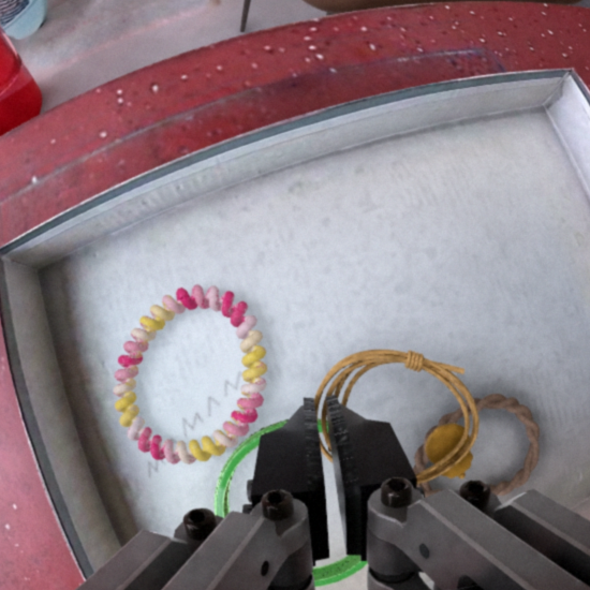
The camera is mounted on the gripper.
the brown braided hair tie at pixel (493, 399) compared to the pale blue container at pixel (25, 21), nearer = brown braided hair tie
depth at the pink yellow spiral hair tie at pixel (128, 374) (centimeters) = 16.2
depth reading for the point at (53, 273) (centimeters) = 18.1
the brown braided hair tie at pixel (493, 399) to the pale blue container at pixel (25, 21) straight line (centimeters) = 137.4
estimated 3D distance, the point at (396, 537) to the pink yellow spiral hair tie at pixel (128, 374) (centimeters) = 13.6
the point at (394, 282) z distance from camera (centimeters) = 17.8
sensor-to-point at (396, 537) distance (centimeters) = 5.7
